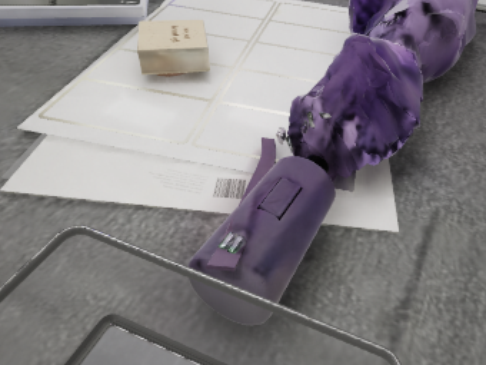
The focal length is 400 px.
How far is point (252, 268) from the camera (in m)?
0.151
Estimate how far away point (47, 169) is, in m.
0.233
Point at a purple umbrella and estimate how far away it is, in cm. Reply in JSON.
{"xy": [270, 224], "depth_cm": 16.7}
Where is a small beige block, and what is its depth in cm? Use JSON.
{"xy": [172, 57], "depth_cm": 30.1}
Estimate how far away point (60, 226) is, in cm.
20.8
